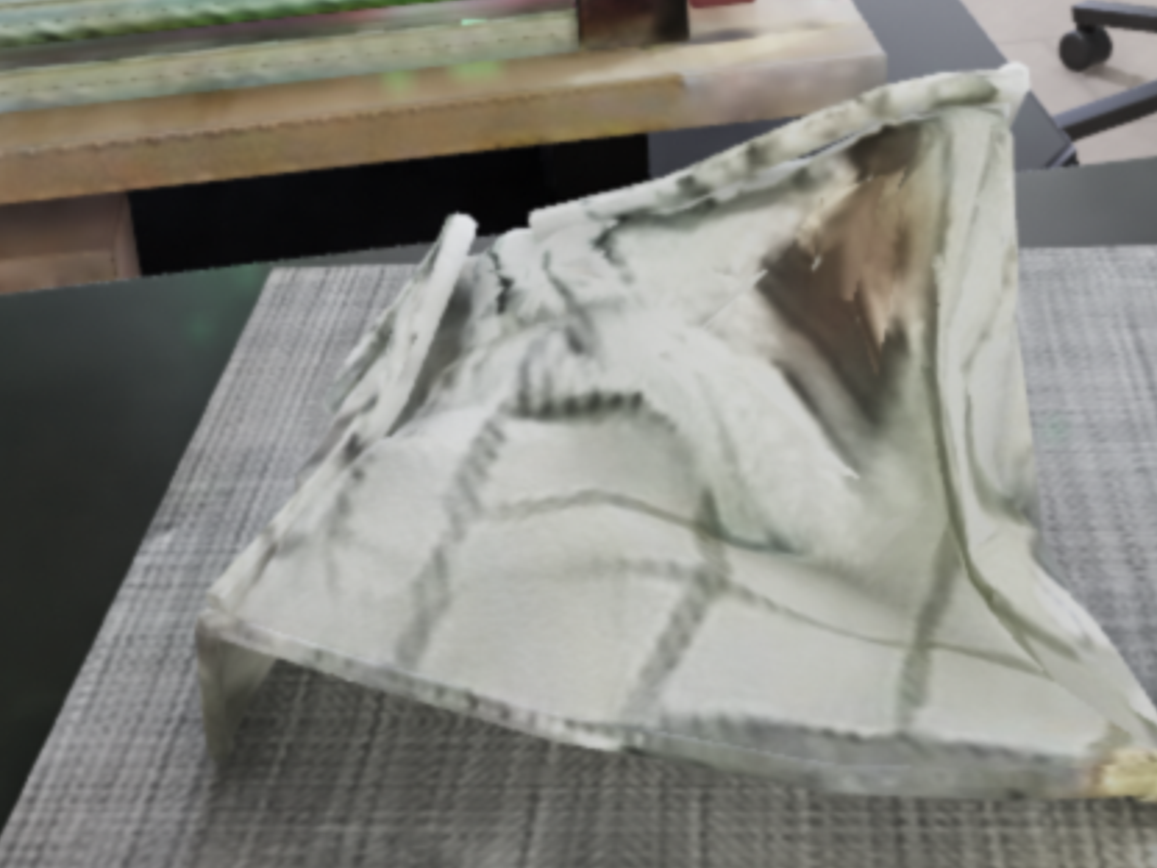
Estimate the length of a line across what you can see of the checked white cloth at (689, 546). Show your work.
True size ≈ 15.8 cm
Opposite edges: (200, 686), (1034, 448)
Apparent size = √((1034 − 200)² + (686 − 448)²) = 867 px
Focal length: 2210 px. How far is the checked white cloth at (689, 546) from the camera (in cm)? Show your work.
Depth = focal length × true size ÷ apparent size = 2210 × 15.8 ÷ 867 = 40.3 cm
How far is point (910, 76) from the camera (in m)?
1.091
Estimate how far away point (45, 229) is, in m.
0.808
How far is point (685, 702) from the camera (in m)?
0.339
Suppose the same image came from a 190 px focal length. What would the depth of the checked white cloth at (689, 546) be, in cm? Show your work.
Depth = focal length × true size ÷ apparent size = 190 × 15.8 ÷ 867 = 3.5 cm
